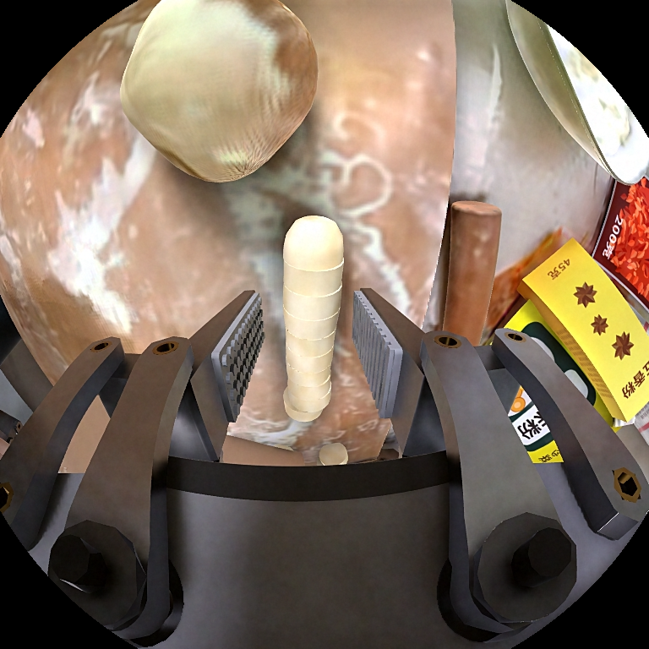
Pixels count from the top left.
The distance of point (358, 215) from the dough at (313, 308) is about 1.8in.
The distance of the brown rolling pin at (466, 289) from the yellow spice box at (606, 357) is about 5.1in.
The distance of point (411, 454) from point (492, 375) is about 1.0in.
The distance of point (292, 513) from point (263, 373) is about 5.4in.
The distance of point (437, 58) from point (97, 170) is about 6.4in.
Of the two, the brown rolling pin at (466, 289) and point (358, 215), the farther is the brown rolling pin at (466, 289).
